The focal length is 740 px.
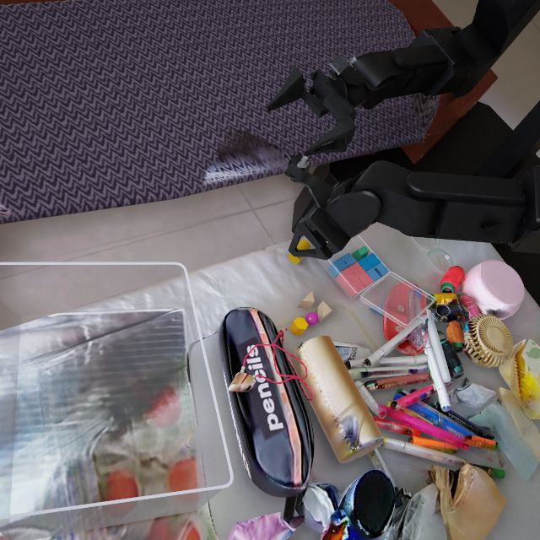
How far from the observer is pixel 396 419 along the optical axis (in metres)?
1.04

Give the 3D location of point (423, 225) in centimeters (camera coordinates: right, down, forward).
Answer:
(19.9, -5.8, 96.9)

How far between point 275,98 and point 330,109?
9.2 cm

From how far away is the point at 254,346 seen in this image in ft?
3.17

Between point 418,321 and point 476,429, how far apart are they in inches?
7.03

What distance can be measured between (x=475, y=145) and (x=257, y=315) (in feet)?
3.26

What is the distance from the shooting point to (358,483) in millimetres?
898

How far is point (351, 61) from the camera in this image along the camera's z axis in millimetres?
1143

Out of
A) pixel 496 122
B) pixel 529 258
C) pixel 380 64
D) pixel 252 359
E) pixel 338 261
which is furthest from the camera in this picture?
pixel 496 122

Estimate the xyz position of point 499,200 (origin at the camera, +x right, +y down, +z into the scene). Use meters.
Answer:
(0.290, -0.088, 0.941)

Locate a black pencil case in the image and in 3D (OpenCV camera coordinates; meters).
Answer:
[267, 458], at (-0.003, 0.224, 0.885)

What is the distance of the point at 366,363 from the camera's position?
1.06 meters

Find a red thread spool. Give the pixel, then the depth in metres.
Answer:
[451,280], 1.205 metres

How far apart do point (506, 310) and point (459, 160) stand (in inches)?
24.40

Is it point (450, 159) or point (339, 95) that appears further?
point (450, 159)

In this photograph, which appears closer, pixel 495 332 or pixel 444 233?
pixel 444 233

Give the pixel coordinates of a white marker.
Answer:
(408, 333)

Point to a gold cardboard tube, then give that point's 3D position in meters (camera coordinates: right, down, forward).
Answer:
(346, 402), at (0.098, 0.170, 0.958)

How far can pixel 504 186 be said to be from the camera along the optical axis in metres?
0.96

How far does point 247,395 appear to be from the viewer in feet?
3.05

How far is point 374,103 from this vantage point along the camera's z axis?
4.078ft
